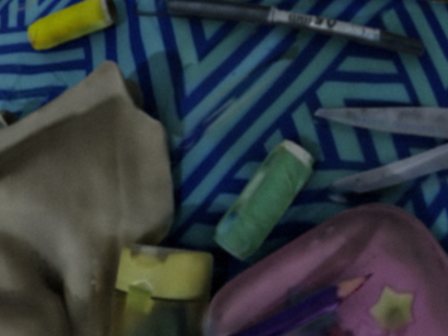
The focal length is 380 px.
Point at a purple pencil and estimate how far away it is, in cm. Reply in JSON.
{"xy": [283, 317], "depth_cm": 11.7}
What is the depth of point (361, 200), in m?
0.175
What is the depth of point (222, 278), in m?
0.180
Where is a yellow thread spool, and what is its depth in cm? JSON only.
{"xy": [54, 30], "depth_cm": 20.7}
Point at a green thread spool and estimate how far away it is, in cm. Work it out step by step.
Location: (258, 201)
Edge pixels: (227, 250), (301, 148)
Span in pixels = sqrt((301 - 227)**2 + (250 - 148)**2) = 126 px
Actual span ~ 5.6 cm
Distance = focal length * actual span / span in pixels = 380 * 5.6 / 126 = 16.9 cm
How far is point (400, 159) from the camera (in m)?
0.175
